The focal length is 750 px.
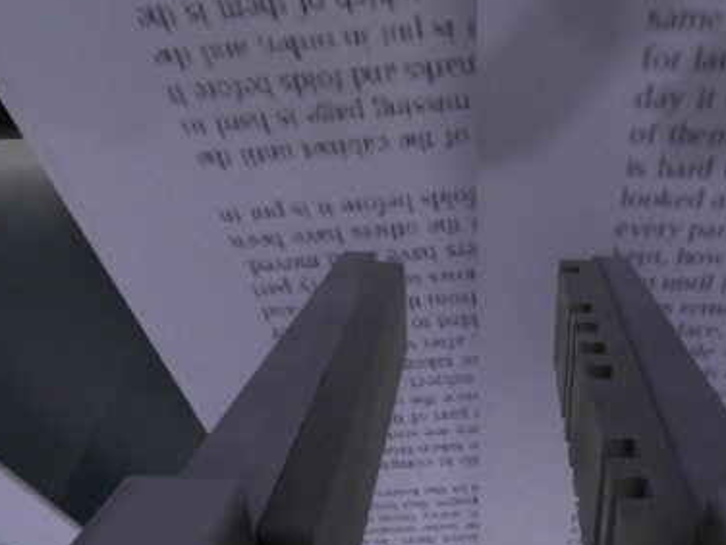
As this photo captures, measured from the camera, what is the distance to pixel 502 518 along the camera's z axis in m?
0.148

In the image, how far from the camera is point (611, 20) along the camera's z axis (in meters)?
0.081

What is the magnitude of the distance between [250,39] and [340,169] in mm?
20

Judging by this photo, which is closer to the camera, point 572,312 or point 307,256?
point 572,312

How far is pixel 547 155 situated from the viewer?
0.306ft

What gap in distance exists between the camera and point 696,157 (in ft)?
0.295

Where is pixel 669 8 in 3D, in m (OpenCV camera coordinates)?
(0.034, -0.029, 0.079)

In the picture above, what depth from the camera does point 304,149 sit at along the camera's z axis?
10.6 cm

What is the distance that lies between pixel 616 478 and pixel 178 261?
9.3cm

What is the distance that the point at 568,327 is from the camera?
66mm

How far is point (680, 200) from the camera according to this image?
94 millimetres

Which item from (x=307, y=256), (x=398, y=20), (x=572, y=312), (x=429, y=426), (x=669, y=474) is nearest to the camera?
(x=669, y=474)

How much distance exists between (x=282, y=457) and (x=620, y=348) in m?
0.027

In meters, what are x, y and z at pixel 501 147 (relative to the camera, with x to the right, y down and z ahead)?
(0.018, -0.016, 0.094)

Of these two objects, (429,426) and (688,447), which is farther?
(429,426)

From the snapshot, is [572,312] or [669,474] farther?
[572,312]

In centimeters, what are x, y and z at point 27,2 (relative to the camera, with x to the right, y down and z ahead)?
(-3.8, -3.2, 9.9)

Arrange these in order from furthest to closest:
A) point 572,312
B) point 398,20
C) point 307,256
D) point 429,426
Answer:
1. point 429,426
2. point 307,256
3. point 398,20
4. point 572,312

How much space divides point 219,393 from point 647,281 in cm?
8.0

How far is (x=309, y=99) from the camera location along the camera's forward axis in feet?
0.331

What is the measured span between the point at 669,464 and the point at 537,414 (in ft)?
0.283

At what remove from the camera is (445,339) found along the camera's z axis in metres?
0.126

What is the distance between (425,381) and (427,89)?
56 mm
